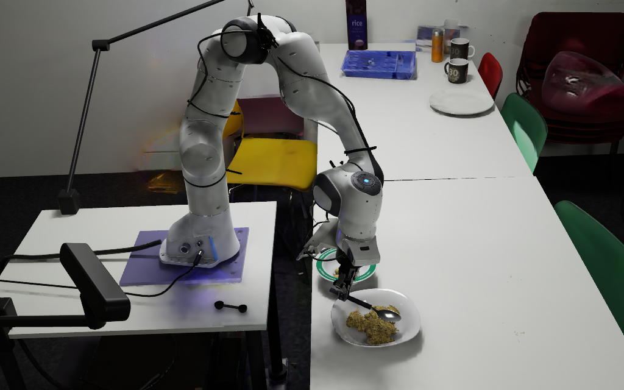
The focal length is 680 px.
Looking through the camera, the white plate at (441, 99) is about 2.87 m away.
Between the black mug at (459, 66) and the white bowl at (377, 296), the object deeper in the scene is the black mug.
Along the camera's viewing axis, the blue tray at (389, 63) is 3.21 m out.
